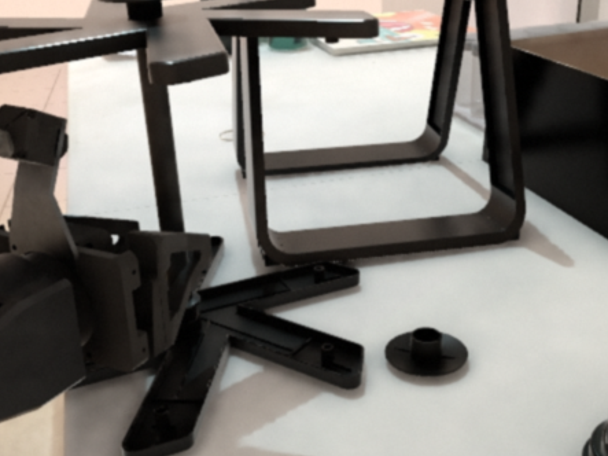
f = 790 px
### Which is the far one, the spot at (574, 147) or the black round cap seen at (136, 6)? Return JSON.
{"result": "spot at (574, 147)"}

### What distance separates the spot at (94, 258) from the camera, in centimetres? Return JSON.
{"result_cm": 39.8}

### Now find how far the spot at (94, 258) is from the spot at (523, 453). Use centimetres. Return JSON.
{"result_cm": 23.9}

### How far is it from the black round cap seen at (136, 6) over to the spot at (420, 70), in centimetres? Return JSON.
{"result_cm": 83.9}

### Please report the distance between the lens and the spot at (511, 367). Use centimetres. Return JSON.
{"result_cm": 46.9}

### Estimate the distance from the camera to the spot at (420, 70). Use centimetres. Return JSON.
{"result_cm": 121.8}

### When you look at this photo, can you tell me which of the two, the spot at (523, 453) or the spot at (277, 142), is positioned farther away from the camera that took it? Return JSON.
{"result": "spot at (277, 142)"}

### At what distance from the camera does the spot at (507, 386) appear, in centimetres? Return JSON.
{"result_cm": 45.1}

